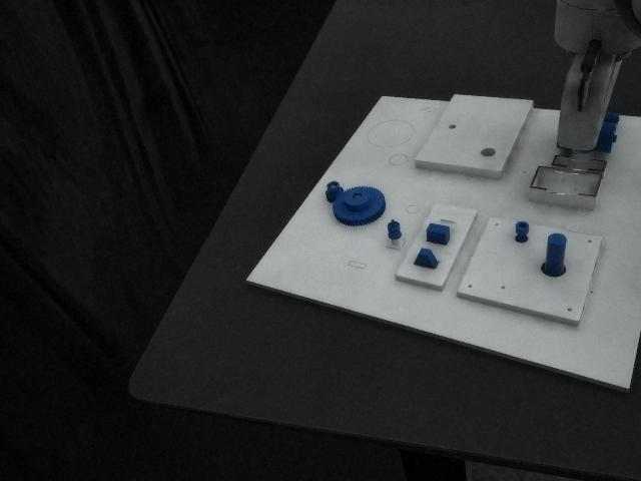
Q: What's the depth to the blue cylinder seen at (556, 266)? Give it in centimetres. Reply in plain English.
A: 54.9 cm, roughly.
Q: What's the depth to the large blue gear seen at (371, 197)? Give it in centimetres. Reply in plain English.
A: 67.9 cm, roughly.
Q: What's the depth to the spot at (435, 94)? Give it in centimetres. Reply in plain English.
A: 85.7 cm, roughly.
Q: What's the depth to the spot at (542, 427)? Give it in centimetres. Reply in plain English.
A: 47.2 cm, roughly.
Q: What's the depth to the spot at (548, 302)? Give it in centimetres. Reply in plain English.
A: 53.7 cm, roughly.
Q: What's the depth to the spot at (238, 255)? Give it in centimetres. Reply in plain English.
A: 69.5 cm, roughly.
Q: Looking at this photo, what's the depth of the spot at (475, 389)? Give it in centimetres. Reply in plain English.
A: The spot at (475, 389) sits about 50.8 cm away.
